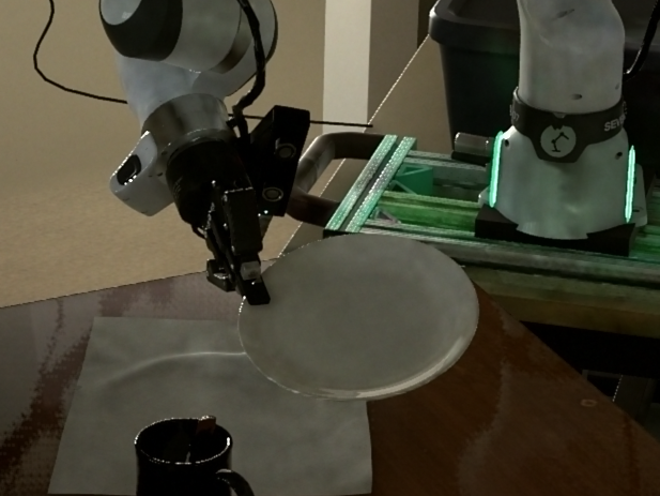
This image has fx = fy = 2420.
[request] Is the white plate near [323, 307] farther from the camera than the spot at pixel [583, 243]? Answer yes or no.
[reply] no
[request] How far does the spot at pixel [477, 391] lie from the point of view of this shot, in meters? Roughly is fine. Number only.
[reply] 2.3
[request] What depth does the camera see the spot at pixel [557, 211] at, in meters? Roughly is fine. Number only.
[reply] 2.6
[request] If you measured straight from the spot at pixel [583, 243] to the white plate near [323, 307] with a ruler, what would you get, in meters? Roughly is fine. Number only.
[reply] 0.5
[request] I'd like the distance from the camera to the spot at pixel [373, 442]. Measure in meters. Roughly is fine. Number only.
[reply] 2.2
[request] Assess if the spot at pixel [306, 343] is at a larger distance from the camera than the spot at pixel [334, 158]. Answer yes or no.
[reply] no
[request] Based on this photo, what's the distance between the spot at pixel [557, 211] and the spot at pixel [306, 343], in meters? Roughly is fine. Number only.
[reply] 0.5
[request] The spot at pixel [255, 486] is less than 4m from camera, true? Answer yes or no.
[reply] yes
